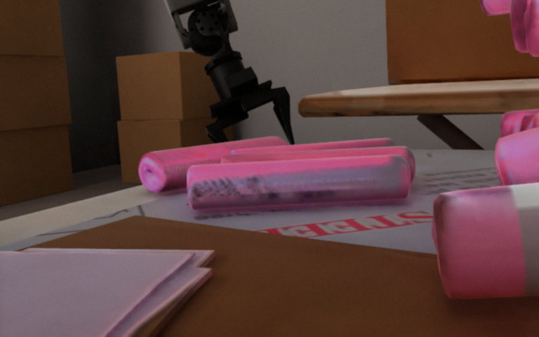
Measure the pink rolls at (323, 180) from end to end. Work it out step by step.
Real size ≈ 12.0 cm
Endpoints: (186, 188), (410, 176)
Apparent size = √((410 - 186)² + (188 - 176)²) = 224 px
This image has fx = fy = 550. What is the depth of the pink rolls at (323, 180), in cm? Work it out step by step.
Distance from the camera = focal length × real size / apparent size = 550 × 12.0 / 224 = 29.5 cm
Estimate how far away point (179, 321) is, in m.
0.15
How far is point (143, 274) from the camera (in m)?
0.17
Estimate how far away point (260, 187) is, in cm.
29.6
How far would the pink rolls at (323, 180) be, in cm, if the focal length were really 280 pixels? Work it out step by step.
Distance from the camera = focal length × real size / apparent size = 280 × 12.0 / 224 = 15.0 cm
